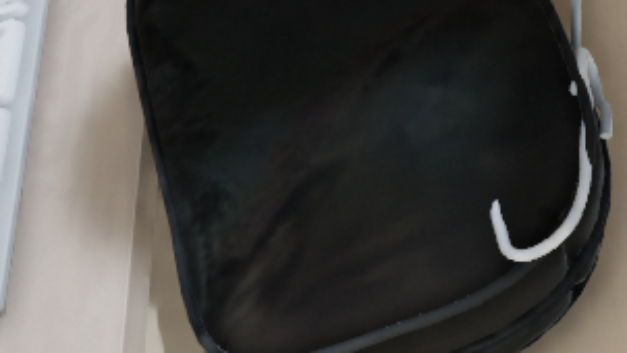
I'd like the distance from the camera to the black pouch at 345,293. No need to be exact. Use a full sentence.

The distance from the camera to the black pouch at 345,293 is 36cm.

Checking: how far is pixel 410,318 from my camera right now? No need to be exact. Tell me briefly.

In camera coordinates, pixel 410,318 has a depth of 35cm.

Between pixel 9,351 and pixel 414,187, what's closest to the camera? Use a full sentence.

In this photo, of pixel 9,351 and pixel 414,187, the one closer to the camera is pixel 414,187.

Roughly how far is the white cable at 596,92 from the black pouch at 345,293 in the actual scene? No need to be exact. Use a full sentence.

Between the white cable at 596,92 and the black pouch at 345,293, the distance is 11cm.

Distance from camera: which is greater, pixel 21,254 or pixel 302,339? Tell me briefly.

For pixel 21,254 versus pixel 302,339, the deeper object is pixel 21,254.

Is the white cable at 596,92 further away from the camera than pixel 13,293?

No

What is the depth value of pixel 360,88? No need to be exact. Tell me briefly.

The z-distance from the camera to pixel 360,88 is 38cm.

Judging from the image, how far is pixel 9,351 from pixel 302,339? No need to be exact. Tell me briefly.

Measured point to point, pixel 9,351 and pixel 302,339 are 14cm apart.

